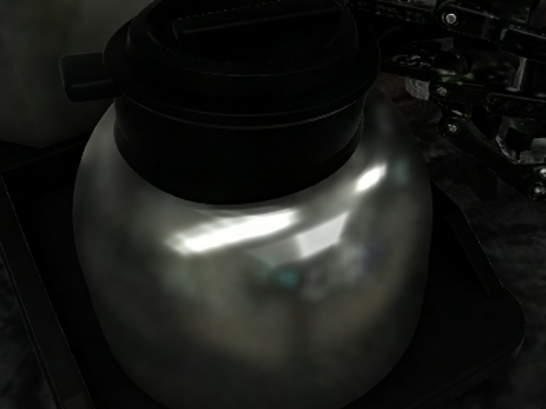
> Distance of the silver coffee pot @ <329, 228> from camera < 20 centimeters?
No
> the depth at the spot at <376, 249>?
I'd say 29.7 centimeters.
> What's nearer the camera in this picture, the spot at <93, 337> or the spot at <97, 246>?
Pretty sure it's the spot at <97, 246>.
